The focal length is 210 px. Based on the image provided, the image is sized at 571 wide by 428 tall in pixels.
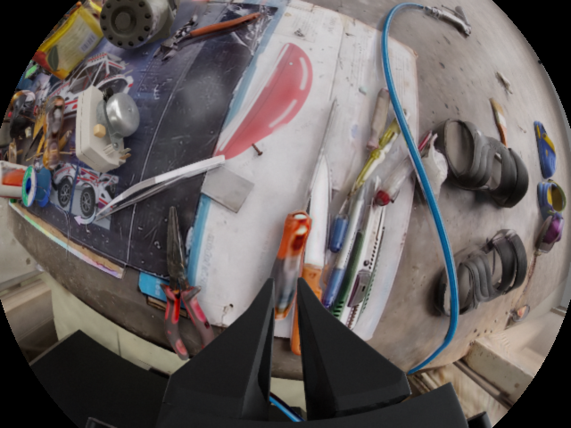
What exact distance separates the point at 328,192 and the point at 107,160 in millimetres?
199

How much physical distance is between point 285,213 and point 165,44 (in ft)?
0.750

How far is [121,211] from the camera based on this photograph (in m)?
0.155

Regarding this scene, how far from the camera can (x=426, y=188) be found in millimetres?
155

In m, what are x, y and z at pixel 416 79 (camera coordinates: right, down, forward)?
(0.174, -0.179, 0.193)

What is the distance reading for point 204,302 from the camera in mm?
169

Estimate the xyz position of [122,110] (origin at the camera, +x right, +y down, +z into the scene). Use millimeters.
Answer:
(-130, -83, 113)

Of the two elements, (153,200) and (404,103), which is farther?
(404,103)

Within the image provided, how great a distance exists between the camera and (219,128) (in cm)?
16.6

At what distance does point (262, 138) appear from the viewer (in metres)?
0.172

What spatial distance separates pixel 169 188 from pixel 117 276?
11.3cm

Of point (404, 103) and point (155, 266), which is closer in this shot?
point (155, 266)

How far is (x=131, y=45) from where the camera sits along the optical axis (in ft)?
0.410

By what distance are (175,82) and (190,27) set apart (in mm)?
84

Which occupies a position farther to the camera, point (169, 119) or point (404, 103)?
point (404, 103)

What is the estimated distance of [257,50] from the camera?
168 millimetres

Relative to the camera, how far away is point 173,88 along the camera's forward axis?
15.8 cm
